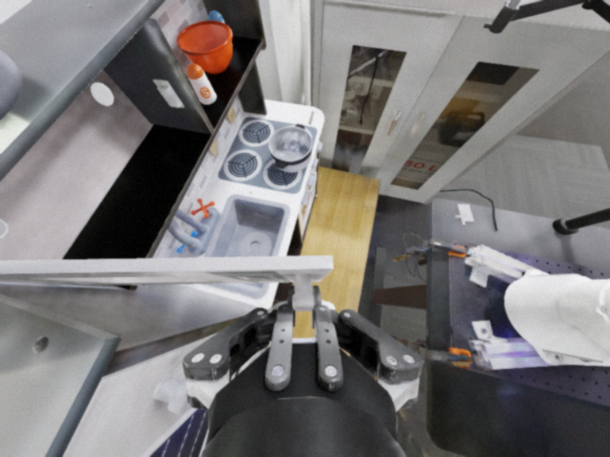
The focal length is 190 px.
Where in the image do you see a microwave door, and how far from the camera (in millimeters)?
[292,266], 120 millimeters

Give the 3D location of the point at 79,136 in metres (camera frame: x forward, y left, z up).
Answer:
(0.271, 0.323, 0.133)

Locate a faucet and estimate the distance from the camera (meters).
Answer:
(180, 233), 0.344 meters

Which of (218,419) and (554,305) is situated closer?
(218,419)

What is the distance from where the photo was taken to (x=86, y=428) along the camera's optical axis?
0.097 meters

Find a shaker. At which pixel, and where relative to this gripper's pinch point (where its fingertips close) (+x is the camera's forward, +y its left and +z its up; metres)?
[199,86], offset (0.151, 0.192, 0.329)

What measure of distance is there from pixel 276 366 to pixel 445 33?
0.977 m

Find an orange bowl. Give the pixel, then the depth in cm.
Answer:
(213, 44), 41.3 cm

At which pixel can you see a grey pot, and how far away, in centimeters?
(289, 156), 58.2 centimeters

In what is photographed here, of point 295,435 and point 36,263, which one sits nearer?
point 295,435

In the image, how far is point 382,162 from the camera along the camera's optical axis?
117.1 centimetres

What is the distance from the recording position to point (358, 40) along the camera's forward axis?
673mm

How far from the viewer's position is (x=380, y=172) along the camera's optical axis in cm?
126.0

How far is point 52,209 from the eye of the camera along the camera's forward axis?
0.261 metres

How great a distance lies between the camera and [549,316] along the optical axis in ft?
1.138

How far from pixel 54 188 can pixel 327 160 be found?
3.964ft

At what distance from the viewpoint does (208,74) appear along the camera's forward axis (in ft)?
1.349

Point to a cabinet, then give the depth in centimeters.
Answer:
[357, 108], 90.1 centimeters

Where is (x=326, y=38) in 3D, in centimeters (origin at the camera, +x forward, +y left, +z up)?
(69.0, -7.7, 69.5)

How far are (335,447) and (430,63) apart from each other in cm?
101.0

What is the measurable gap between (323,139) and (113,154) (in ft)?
3.279

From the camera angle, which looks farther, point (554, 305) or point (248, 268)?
point (554, 305)

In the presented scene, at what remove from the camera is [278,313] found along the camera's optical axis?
14.0cm
